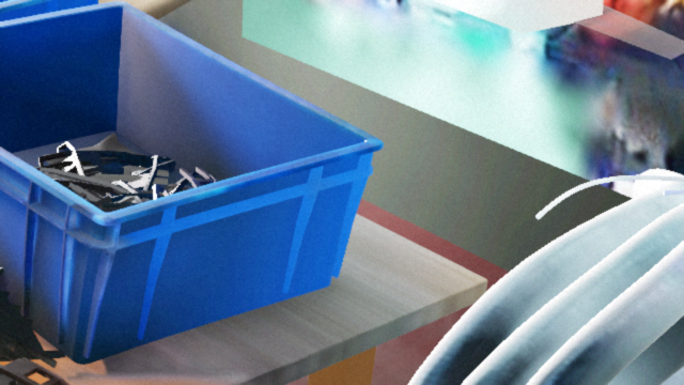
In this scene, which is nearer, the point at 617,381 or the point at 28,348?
the point at 617,381

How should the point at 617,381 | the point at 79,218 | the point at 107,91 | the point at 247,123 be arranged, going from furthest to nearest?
the point at 107,91 > the point at 247,123 > the point at 79,218 > the point at 617,381

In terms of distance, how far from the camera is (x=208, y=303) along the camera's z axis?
59.92 inches

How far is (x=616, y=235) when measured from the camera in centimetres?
145.7

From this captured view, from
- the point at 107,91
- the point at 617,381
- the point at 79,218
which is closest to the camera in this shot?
the point at 617,381

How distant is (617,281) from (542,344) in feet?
0.297

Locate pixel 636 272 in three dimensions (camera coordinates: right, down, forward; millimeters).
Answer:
(203, 55, 1389)

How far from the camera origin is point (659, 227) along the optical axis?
143.4 cm

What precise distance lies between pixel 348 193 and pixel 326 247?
0.048 m

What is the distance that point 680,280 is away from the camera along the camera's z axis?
134.0 centimetres

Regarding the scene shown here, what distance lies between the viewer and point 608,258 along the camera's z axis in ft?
4.585

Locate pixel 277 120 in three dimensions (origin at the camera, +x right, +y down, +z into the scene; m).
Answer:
(-0.052, -0.058, 1.629)

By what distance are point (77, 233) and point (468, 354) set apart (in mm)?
290

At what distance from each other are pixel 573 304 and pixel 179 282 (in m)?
0.310

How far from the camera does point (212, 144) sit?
1.695 m

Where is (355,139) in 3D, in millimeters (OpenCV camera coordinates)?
(10, -41, 1565)

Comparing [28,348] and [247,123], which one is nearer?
[28,348]

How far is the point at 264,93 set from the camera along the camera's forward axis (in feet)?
5.366

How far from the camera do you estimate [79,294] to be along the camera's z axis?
143.7 centimetres

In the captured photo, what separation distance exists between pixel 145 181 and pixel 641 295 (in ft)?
1.719

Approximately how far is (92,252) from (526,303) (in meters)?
0.306

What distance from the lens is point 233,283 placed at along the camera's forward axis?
1.530 m

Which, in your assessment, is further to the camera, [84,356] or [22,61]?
[22,61]
